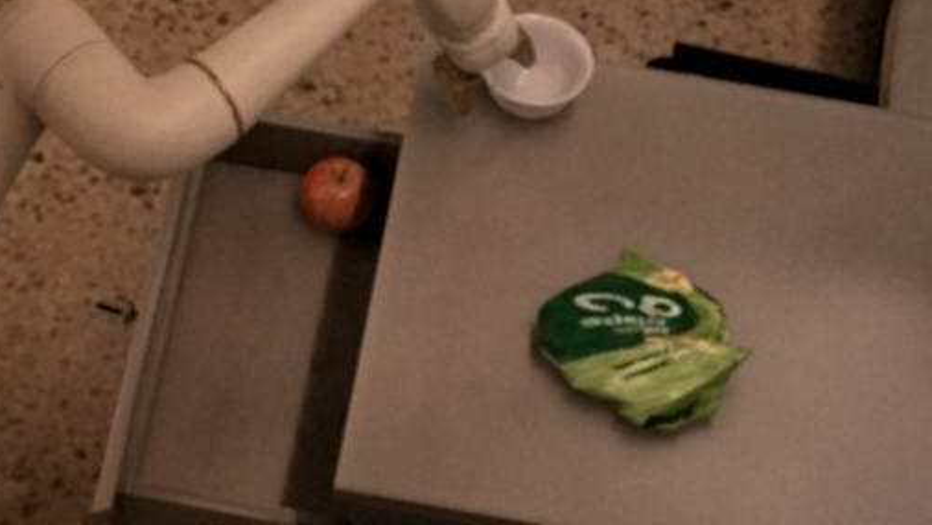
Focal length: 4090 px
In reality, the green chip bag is 0.2 metres wide.
